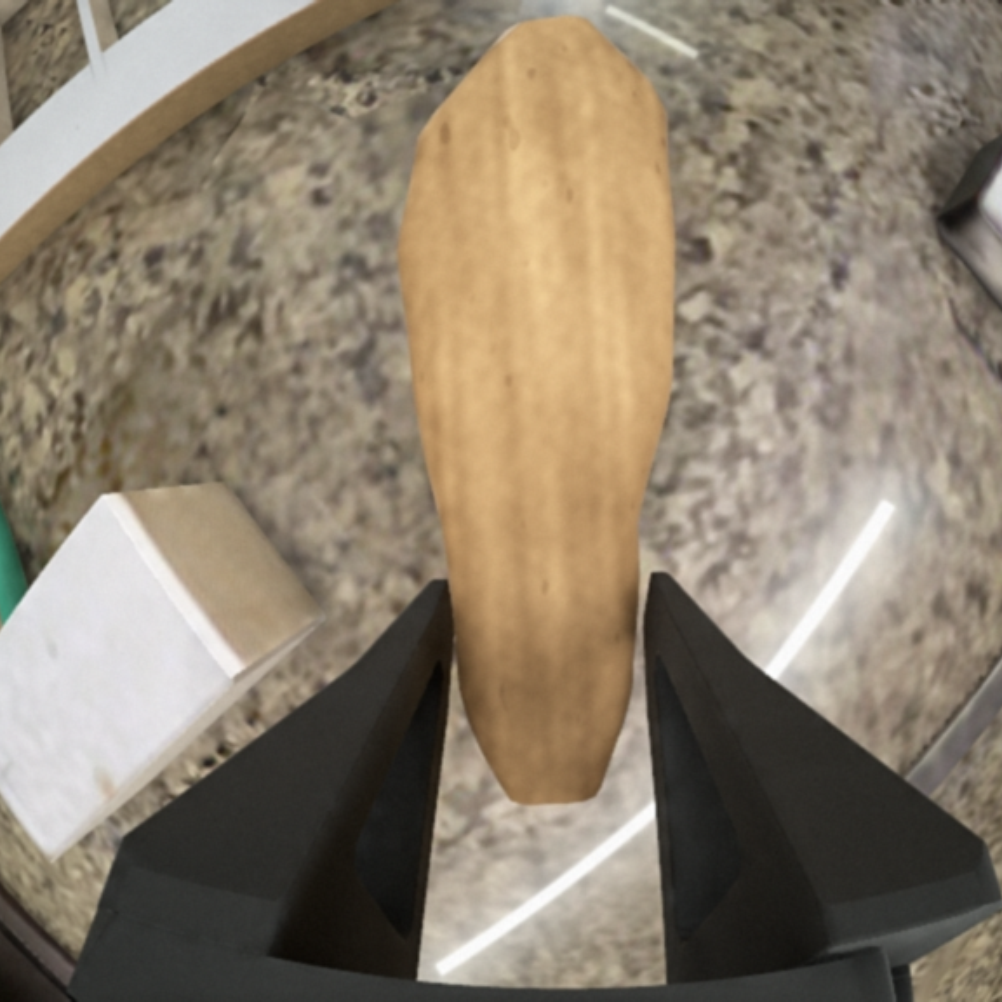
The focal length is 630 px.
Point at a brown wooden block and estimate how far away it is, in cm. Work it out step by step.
Pixel: (588, 373)
Edge pixels: (415, 410), (665, 410)
Apparent size = 665 - 415 = 250 px
Actual size ≈ 4.1 cm
Distance = focal length * actual size / apparent size = 630 * 4.1 / 250 = 10.3 cm
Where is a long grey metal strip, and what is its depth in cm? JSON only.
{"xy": [987, 707], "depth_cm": 15.7}
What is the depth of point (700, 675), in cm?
7.5
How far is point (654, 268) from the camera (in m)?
0.098
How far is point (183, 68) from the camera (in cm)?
13.9
